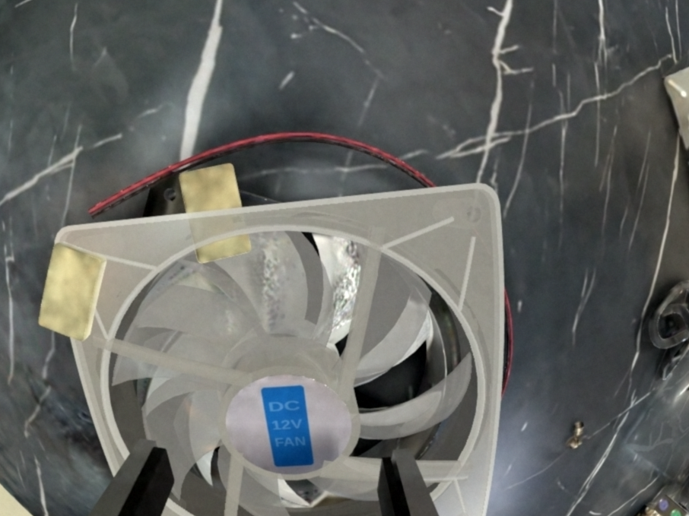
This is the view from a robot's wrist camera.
Before approaching the point at (684, 125), the arm must first move 21 cm right and 10 cm up.
Before approaching the point at (448, 346), the arm must first move 5 cm right and 1 cm up.
Before approaching the point at (221, 188), the arm must first move 1 cm left and 6 cm up.
The arm brings its fingertips to the grey computer fan seen at (250, 355) by translating the gripper 1 cm left, 1 cm up and 3 cm forward.
The approach-axis offset between the TCP and the point at (684, 125) is 7 cm.
For the fingertips to be even with the point at (221, 188), the arm must advance 3 cm.
